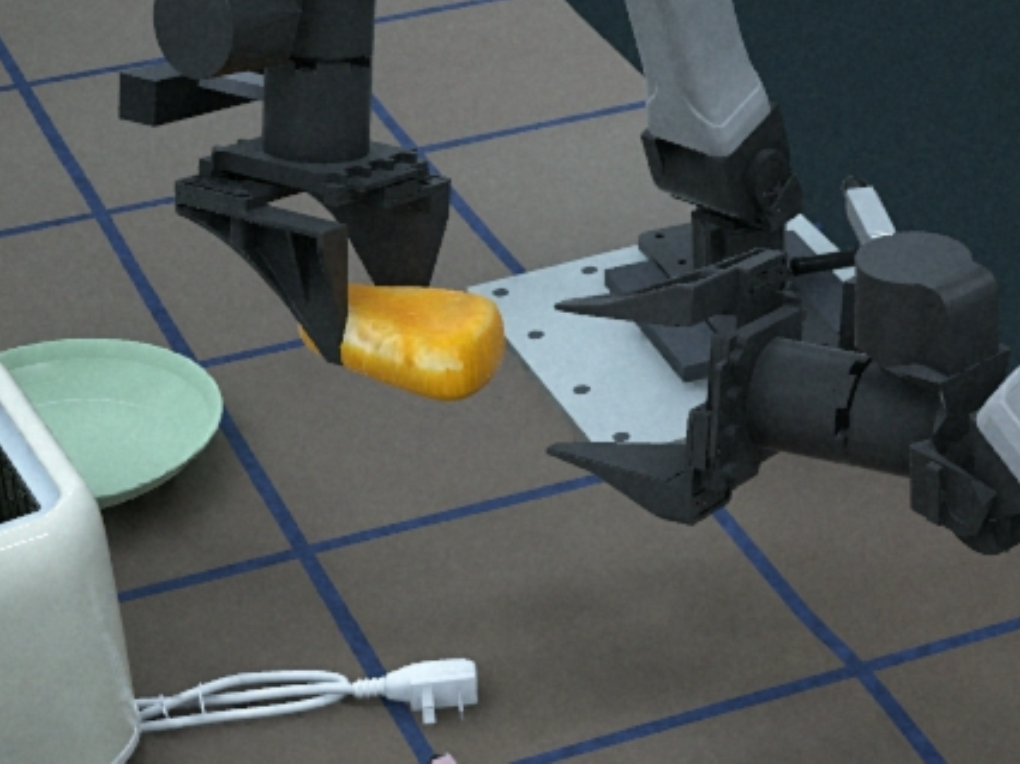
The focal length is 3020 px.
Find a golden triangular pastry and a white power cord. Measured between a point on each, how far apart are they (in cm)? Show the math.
Golden triangular pastry: at (435, 330), depth ≈ 154.0 cm
White power cord: at (255, 676), depth ≈ 165.7 cm
Difference across the image ≈ 22.4 cm
Depth difference = 165.7 - 154.0 = 11.7 cm
Total distance = sqrt(difference across the image^2 + depth difference^2) = sqrt(22.4^2 + 11.7^2) = 25.3 cm
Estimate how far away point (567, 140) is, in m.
2.270
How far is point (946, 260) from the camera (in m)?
1.476
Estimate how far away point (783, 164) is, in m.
1.925
